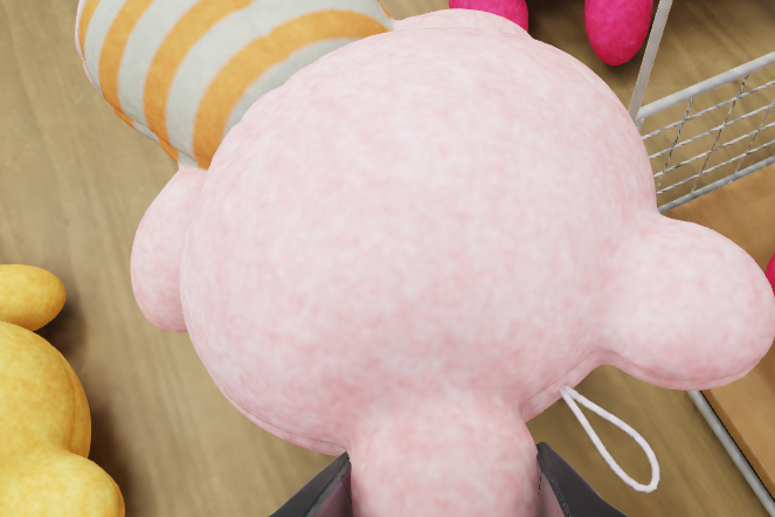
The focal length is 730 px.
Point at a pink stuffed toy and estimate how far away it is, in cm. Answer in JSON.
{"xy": [305, 205], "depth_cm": 12.9}
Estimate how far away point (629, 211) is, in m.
0.14
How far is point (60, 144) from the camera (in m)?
0.35
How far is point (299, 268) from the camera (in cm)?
12.8
